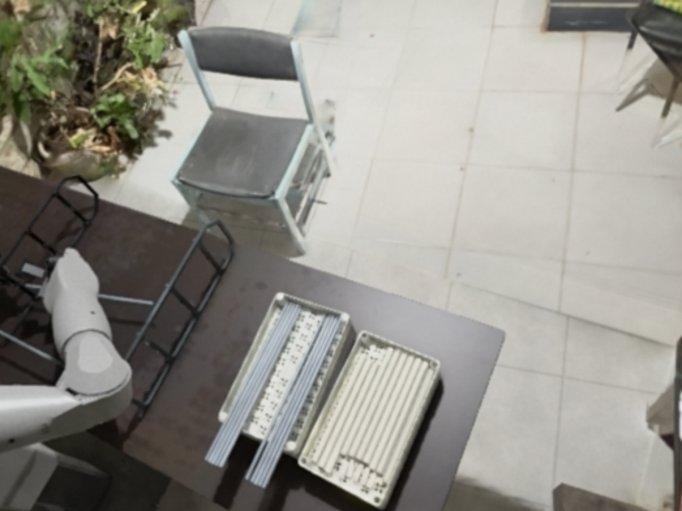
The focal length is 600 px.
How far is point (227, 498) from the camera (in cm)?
128.0
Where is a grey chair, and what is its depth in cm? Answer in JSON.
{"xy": [256, 153], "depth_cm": 221.0}
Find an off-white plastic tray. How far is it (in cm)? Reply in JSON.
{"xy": [324, 419], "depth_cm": 127.2}
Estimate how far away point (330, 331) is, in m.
1.32
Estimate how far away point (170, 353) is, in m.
1.49
